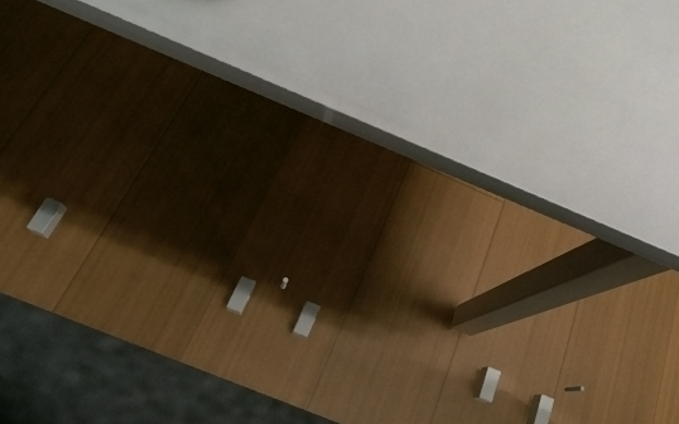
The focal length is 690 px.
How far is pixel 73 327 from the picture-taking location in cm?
109.7

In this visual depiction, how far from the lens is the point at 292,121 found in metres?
1.221

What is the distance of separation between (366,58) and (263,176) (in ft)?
2.519

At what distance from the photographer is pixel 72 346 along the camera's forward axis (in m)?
1.090

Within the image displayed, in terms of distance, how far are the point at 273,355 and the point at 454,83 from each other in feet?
2.499

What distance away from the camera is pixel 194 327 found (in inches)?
44.08

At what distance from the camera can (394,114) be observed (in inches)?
16.86

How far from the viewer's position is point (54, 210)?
110.5 centimetres

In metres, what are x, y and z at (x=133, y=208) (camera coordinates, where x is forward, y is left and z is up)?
(1.152, 0.305, 0.013)

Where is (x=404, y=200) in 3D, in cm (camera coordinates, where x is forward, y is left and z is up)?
(121.0, -11.9, 2.4)

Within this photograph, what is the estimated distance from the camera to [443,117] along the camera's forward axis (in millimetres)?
432

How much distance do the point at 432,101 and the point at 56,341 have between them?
826 mm

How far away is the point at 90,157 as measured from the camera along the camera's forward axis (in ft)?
3.821

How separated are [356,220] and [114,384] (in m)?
0.416

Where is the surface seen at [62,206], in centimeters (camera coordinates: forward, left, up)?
(111.5, 39.1, 1.8)

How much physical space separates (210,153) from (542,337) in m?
0.639

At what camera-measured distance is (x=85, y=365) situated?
1086 mm

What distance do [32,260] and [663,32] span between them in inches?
37.41
